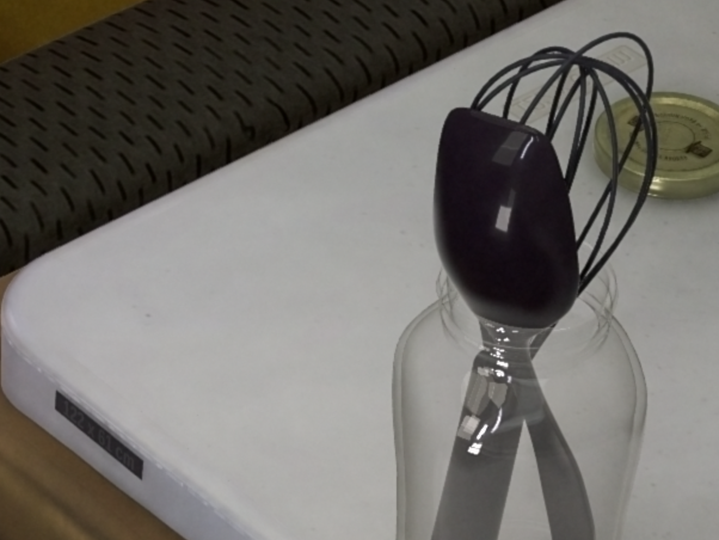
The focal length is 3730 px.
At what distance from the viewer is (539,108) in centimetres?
162.3

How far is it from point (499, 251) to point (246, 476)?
0.837ft

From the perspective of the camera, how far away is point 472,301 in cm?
122.8

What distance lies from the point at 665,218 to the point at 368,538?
0.789 ft

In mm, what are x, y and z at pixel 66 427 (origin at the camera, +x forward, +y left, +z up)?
(1478, 116, -62)

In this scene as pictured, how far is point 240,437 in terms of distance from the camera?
144.1 centimetres

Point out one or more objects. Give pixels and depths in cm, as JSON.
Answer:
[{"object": "black spoon", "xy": [496, 234], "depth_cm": 119.7}, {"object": "black whisk", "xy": [616, 73], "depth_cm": 119.3}]

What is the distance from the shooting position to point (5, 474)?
1.486 m

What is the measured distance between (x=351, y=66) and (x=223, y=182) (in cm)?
19.6

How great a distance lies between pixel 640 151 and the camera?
5.194 feet

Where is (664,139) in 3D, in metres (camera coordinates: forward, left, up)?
(1.590, -0.130, 0.056)

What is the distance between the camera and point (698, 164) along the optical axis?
1577mm

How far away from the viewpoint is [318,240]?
1542 millimetres

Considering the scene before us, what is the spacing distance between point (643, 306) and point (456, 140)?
0.337m

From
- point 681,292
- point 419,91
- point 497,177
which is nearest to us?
point 497,177

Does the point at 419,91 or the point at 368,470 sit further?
the point at 419,91

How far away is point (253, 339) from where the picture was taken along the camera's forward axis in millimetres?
1489

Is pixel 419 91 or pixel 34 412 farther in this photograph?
pixel 419 91
